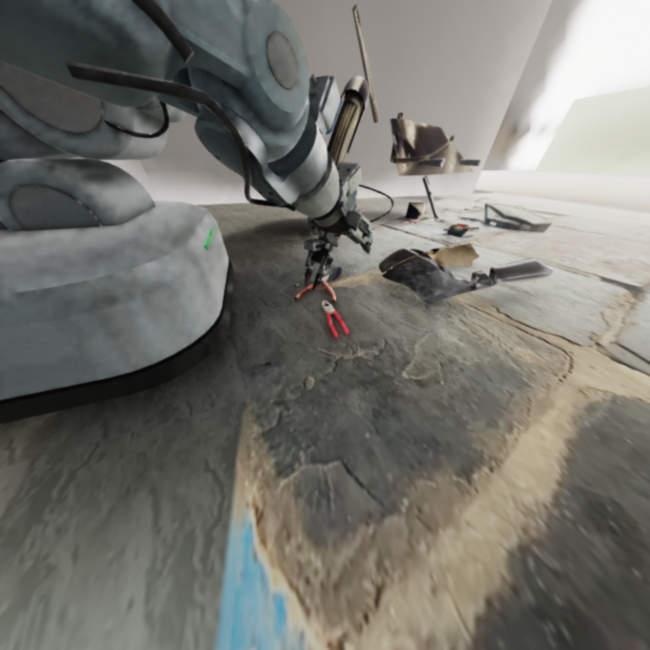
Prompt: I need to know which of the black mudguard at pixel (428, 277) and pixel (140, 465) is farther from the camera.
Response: the black mudguard at pixel (428, 277)

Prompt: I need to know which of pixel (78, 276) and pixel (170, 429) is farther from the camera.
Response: pixel (170, 429)

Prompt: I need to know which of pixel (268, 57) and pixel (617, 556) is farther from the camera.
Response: pixel (617, 556)

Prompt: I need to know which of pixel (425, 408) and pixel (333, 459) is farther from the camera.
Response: pixel (425, 408)

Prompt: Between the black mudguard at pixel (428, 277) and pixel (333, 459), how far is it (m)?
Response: 0.53m

